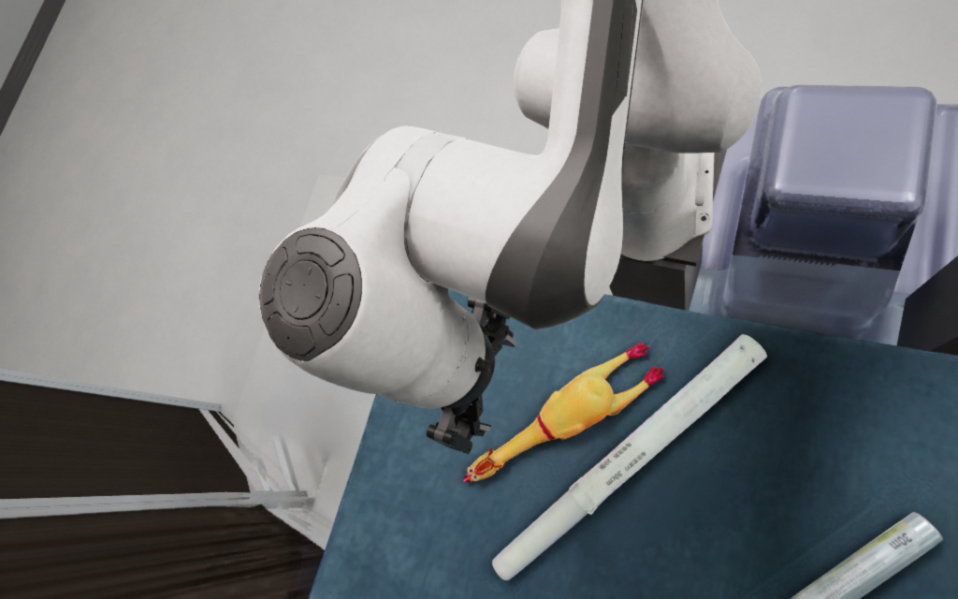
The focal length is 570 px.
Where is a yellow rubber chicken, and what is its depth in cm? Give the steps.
Position in the image: (561, 423)
Opposite edges: (549, 397), (569, 436)
Size in pixels = √((569 - 549)² + (436 - 397)²) = 44 px
True size ≈ 6.4 cm
Depth = focal length · true size / size in pixels = 570 · 6.4 / 44 = 82.9 cm
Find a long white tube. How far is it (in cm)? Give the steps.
Position in the image: (674, 408)
Opposite edges: (497, 574), (757, 342)
Size in pixels = √((757 - 497)² + (574 - 342)²) = 348 px
True size ≈ 48.0 cm
Depth = focal length · true size / size in pixels = 570 · 48.0 / 348 = 78.6 cm
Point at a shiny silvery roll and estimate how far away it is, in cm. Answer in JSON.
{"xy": [917, 543], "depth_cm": 65.6}
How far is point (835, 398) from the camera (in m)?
0.756
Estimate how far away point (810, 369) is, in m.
0.775
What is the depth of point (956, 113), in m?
1.120
